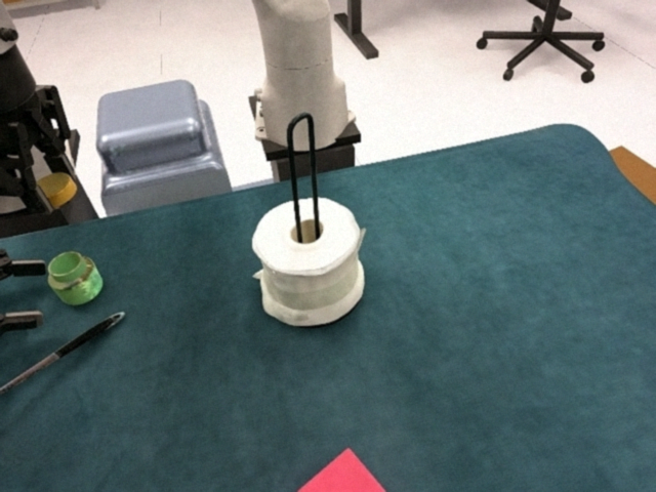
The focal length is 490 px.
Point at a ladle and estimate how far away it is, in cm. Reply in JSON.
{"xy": [97, 329], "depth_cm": 60.5}
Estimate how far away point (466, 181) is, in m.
0.778
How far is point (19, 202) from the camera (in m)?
0.778
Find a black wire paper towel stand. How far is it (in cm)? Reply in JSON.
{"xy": [291, 125], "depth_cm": 44.9}
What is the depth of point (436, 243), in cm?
68.9
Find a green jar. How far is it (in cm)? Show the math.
Pixel: (85, 278)
Opposite edges: (59, 255), (89, 300)
Span in the image = sqrt((89 - 59)^2 + (300 - 255)^2) = 54 px
True span: about 7.0 cm
Distance = focal length * true span / span in the image = 490 * 7.0 / 54 = 63.5 cm
